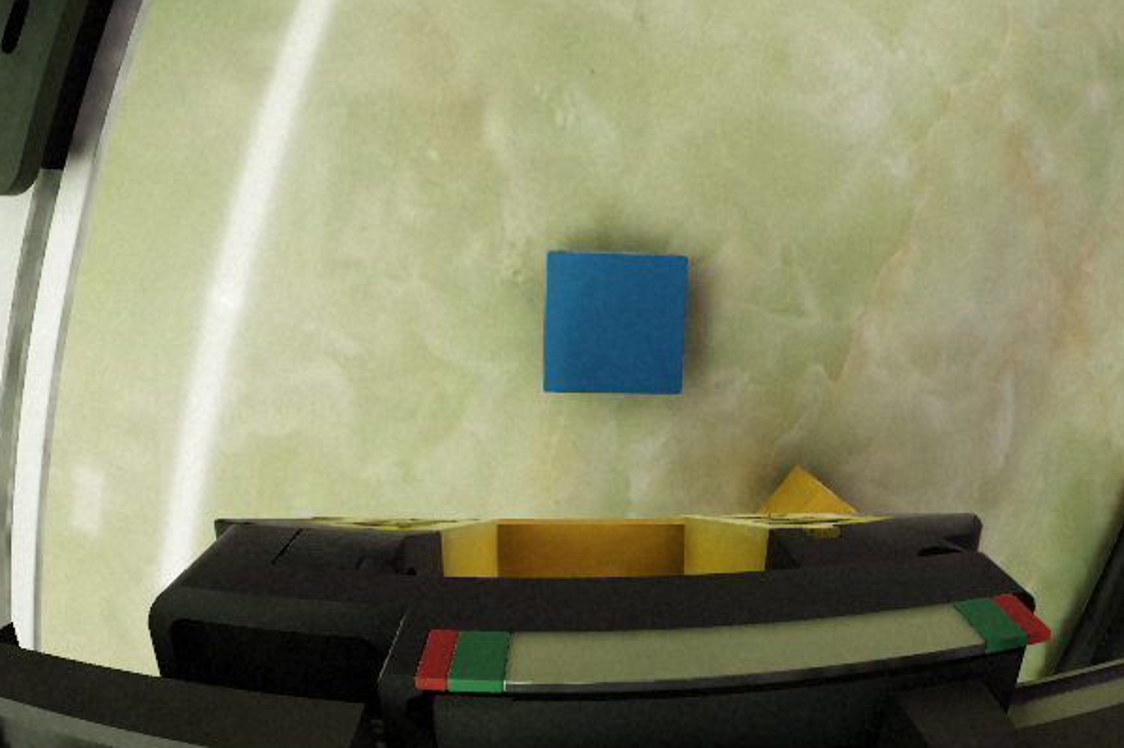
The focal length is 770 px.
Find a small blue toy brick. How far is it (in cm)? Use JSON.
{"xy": [628, 342], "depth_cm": 17.3}
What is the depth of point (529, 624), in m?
0.050
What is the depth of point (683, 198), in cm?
19.4
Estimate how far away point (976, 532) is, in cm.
7.4
